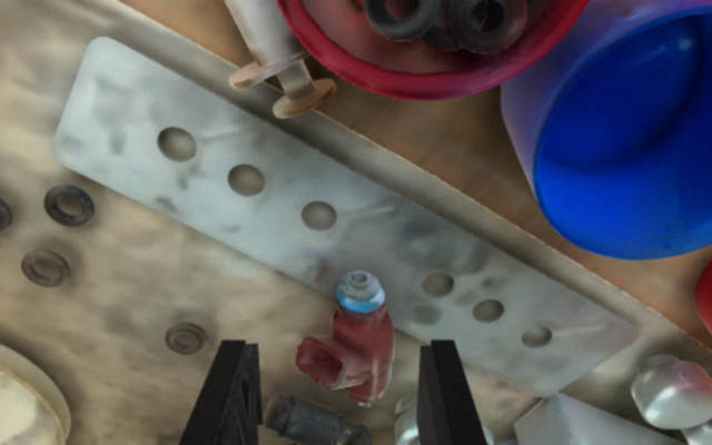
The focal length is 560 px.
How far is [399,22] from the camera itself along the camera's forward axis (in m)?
0.100

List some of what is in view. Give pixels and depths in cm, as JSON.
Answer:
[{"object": "red injector", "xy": [365, 372], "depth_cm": 16.7}, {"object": "perforated steel plate", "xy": [263, 221], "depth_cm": 16.3}, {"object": "silver fitting", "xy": [681, 405], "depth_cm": 18.3}, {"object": "seal", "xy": [467, 33], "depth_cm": 10.1}]

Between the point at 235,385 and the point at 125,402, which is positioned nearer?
the point at 235,385

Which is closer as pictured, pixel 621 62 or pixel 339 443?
pixel 621 62

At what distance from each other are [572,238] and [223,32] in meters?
0.097

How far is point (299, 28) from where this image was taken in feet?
0.318

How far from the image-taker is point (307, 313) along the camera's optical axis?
0.619 feet

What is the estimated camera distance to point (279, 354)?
7.87 inches

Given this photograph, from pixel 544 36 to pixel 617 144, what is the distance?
6.6 centimetres

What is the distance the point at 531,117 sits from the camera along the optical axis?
115mm

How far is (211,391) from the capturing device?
13.6 cm

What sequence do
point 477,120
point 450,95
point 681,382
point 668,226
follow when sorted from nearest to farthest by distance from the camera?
point 450,95 → point 668,226 → point 477,120 → point 681,382

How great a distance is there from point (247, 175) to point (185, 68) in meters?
0.033

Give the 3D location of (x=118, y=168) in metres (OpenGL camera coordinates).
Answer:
(-0.065, 0.015, -0.154)

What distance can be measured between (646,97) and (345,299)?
9.8 cm

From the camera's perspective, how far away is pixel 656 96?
14.6cm

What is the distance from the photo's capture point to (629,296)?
0.604 feet

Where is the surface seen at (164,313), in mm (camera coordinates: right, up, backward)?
(-65, -31, -189)
